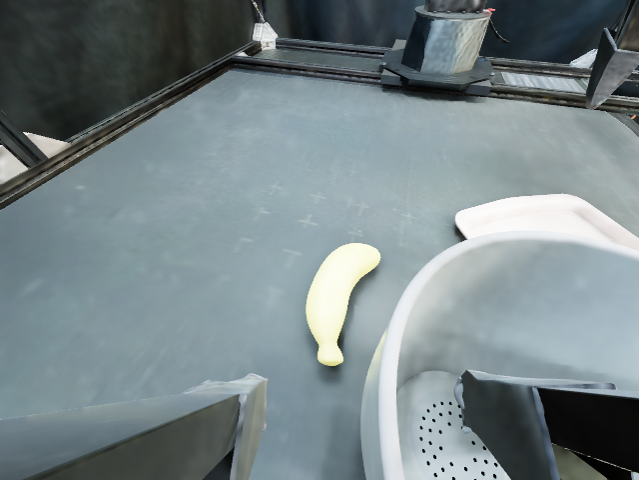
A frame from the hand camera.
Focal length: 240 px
Has the yellow banana near x=321, y=298 got more than 7 centimetres of space between it and the camera?
Yes.
Range to the spot at pixel x=288, y=93? Spell it out.
Forty-four centimetres.
how far away is the spot at pixel x=61, y=341 from the yellow banana near x=321, y=298
Spell it out.
Eighteen centimetres.
Checking: how far is the spot at pixel x=458, y=161 from the spot at pixel x=579, y=66? Spell it out.
Forty-eight centimetres.
what depth is the spot at pixel x=99, y=414 at
Spell it out.
Three centimetres.
Does the camera see the spot at pixel x=569, y=21 at a greater distance than the spot at pixel x=458, y=161?
Yes.
distance the spot at pixel x=99, y=414 and the spot at pixel x=288, y=93
Spell it out.
Fifty-one centimetres.
